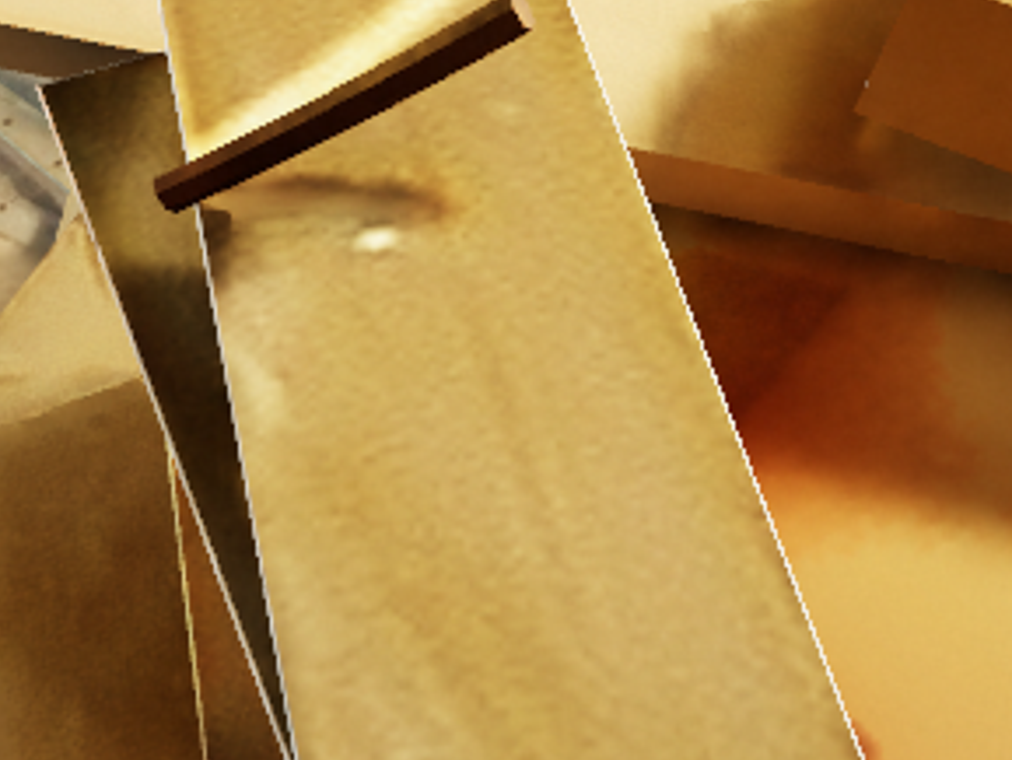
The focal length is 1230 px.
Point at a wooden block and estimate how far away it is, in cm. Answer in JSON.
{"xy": [463, 747], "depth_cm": 9.6}
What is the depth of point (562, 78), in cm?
12.8
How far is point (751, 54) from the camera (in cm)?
27.1
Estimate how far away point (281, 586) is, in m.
0.103
